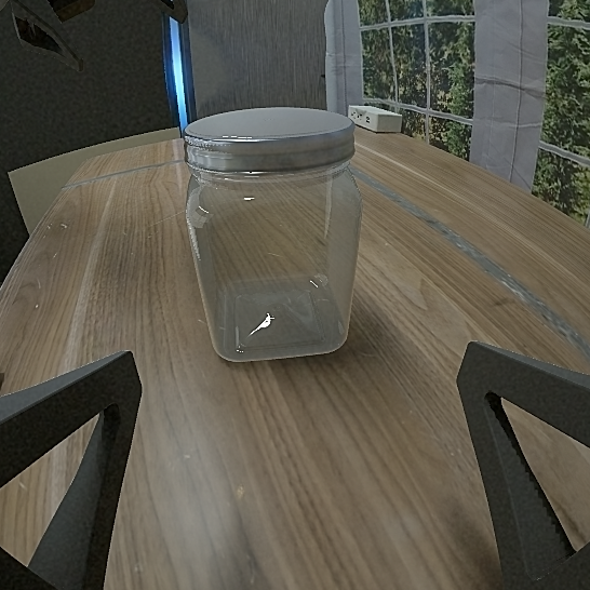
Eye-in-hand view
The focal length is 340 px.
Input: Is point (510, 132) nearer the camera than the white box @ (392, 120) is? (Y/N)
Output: Y
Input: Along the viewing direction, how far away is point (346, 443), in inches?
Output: Roughly 6.3 inches.
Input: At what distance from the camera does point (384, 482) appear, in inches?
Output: The camera is 5.6 inches from point (384, 482).
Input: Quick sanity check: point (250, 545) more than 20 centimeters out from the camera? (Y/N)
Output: N
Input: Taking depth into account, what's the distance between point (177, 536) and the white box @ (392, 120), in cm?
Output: I'd say 82.2 centimeters.
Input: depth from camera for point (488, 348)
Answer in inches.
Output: That's 2.9 inches.
